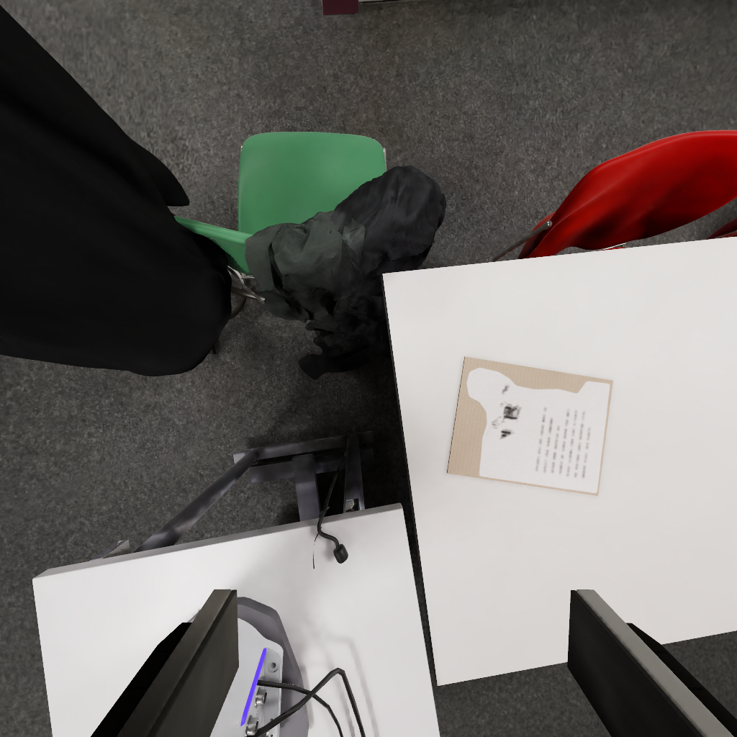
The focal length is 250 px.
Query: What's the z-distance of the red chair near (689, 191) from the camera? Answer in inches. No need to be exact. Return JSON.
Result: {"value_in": 24}
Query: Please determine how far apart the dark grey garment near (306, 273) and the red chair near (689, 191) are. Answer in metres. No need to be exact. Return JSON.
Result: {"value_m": 0.92}
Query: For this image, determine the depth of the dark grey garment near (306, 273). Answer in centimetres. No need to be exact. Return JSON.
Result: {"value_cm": 43}
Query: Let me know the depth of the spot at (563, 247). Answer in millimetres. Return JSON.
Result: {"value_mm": 755}
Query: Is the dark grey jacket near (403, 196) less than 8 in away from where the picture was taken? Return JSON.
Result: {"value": false}
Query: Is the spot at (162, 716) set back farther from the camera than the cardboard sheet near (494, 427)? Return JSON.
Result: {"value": false}
